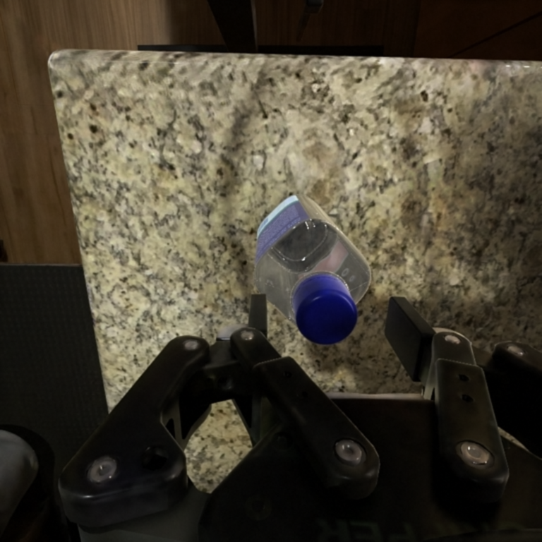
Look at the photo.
* **Wrist-cam up/down from the tool axis toward the bottle at pixel (280, 250):** up
* **lateral and vertical fingertip move to the surface at (255, 98) (meters; count right and up as positive):** -0.036, 0.114
* **the bottle at pixel (280, 250) left/right of gripper:** left
* **closer to TCP (the surface at (362, 176)/the surface at (348, 66)):** surface at (362, 176)
